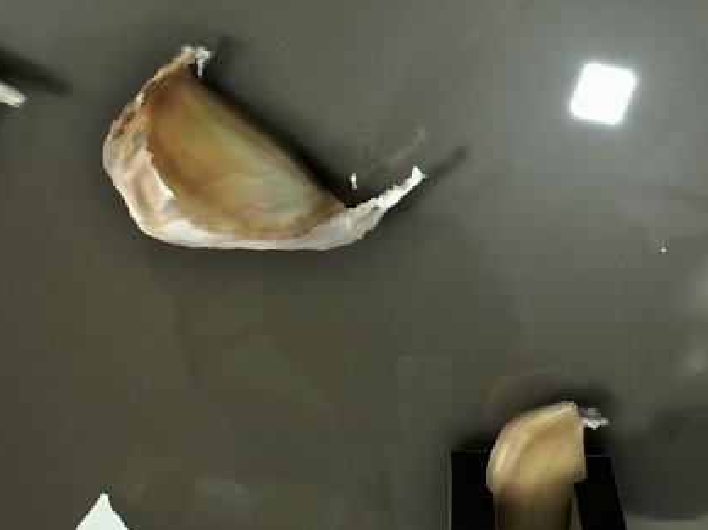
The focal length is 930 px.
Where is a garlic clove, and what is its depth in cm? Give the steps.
Location: (553, 439)
Opposite edges: (487, 462), (572, 489)
Size in the image = √((572 − 487)² + (489 − 462)²) = 89 px
Actual size ≈ 1.4 cm
Distance = focal length × actual size / size in the image = 930 × 1.4 / 89 = 14.6 cm
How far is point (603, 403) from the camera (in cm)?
15.9
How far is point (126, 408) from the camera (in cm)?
16.0
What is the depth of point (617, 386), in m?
0.157
